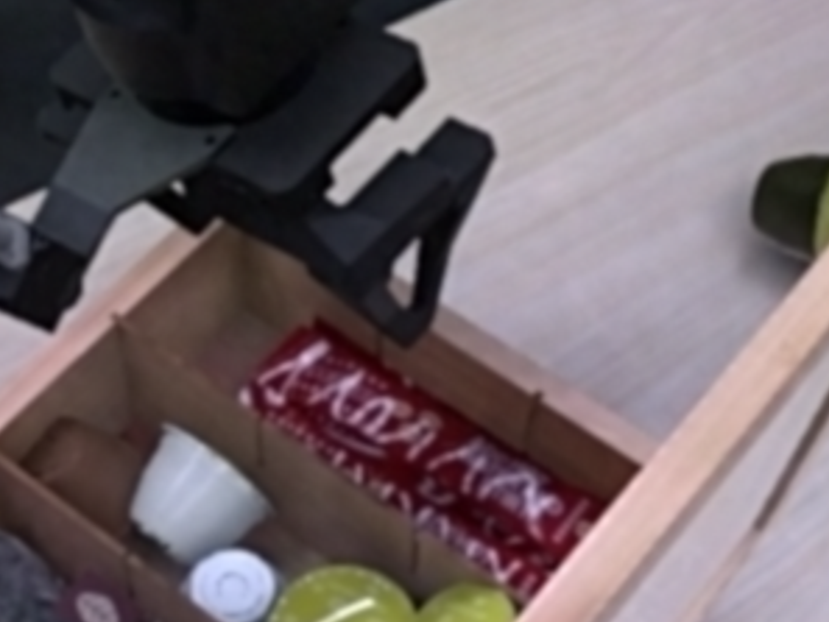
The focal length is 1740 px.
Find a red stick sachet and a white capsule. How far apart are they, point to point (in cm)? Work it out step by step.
Red stick sachet: pixel (526, 481), depth ~ 62.7 cm
White capsule: pixel (196, 514), depth ~ 62.3 cm
Offset in the image plane ~ 11.9 cm
Depth offset = 62.7 - 62.3 = 0.4 cm
Total distance = sqrt(offset in the image plane**2 + depth offset**2) = sqrt(11.9**2 + 0.4**2) = 11.9 cm
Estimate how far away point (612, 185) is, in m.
0.759
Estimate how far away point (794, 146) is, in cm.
77.0
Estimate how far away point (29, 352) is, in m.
0.716
